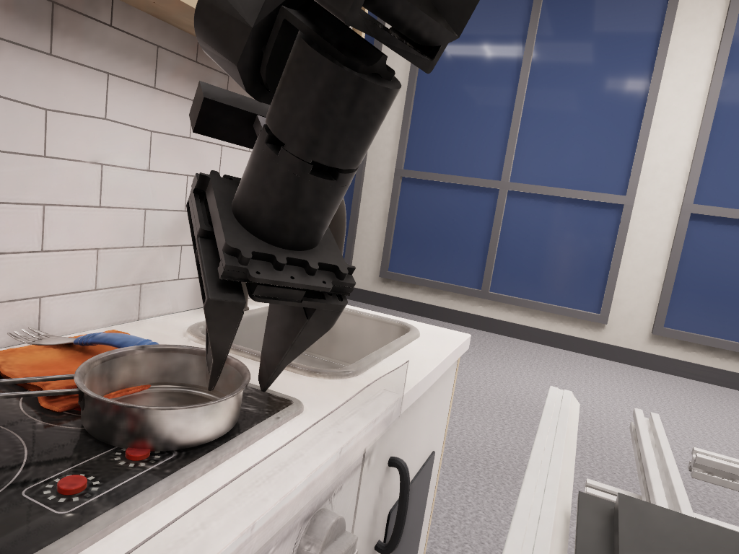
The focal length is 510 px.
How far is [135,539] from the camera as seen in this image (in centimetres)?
21.3

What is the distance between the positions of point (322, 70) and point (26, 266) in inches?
11.99

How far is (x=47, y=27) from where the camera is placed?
0.376m

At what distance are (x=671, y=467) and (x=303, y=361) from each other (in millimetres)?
421

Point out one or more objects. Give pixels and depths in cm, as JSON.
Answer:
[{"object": "blue handled fork", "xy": [105, 340], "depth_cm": 36.4}, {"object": "silver saucepan", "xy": [138, 418], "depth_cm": 26.3}]

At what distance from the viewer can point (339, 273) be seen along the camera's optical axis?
0.983ft

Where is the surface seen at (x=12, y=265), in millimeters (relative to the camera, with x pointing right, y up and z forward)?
(-269, 9, 386)

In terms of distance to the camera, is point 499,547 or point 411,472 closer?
point 411,472

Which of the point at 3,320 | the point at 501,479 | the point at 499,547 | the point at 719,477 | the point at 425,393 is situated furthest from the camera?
the point at 501,479

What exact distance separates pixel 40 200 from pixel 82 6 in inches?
6.06

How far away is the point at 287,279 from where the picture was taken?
10.93 inches

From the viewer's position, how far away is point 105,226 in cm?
45.2

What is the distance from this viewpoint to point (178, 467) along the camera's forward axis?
261mm

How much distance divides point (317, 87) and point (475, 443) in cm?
173.5

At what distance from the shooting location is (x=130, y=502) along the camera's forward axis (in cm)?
22.8

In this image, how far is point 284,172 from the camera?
10.34 inches

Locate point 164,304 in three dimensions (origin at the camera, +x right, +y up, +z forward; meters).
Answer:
(-0.215, -0.029, 0.535)

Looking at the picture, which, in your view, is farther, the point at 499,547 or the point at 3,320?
the point at 499,547
